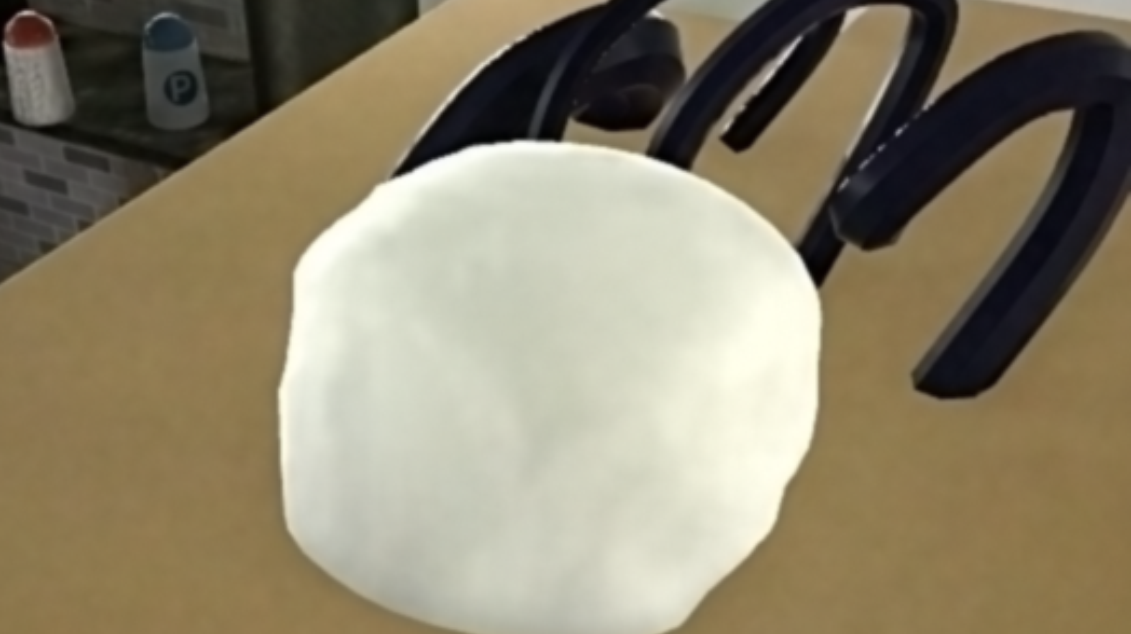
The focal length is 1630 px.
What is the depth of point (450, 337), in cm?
16.9
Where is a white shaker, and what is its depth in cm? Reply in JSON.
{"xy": [29, 91], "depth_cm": 91.2}
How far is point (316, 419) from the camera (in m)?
0.179
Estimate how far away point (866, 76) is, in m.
0.280
